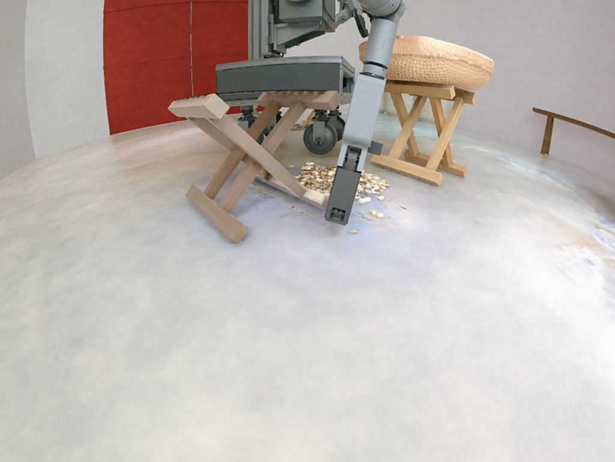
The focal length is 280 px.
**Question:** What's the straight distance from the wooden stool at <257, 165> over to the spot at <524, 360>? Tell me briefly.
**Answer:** I'd say 593 millimeters.

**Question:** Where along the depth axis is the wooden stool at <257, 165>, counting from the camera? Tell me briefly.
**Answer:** Estimated at 577 millimeters.

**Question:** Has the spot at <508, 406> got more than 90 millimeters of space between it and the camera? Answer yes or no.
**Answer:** yes

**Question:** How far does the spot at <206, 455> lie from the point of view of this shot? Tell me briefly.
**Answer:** 183 millimeters, roughly.

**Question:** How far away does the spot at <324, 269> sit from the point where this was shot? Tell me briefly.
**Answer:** It's about 448 millimeters away.

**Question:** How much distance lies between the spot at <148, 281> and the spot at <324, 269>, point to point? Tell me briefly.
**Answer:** About 297 millimeters.

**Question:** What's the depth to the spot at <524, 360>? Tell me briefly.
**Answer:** 253 millimeters from the camera.

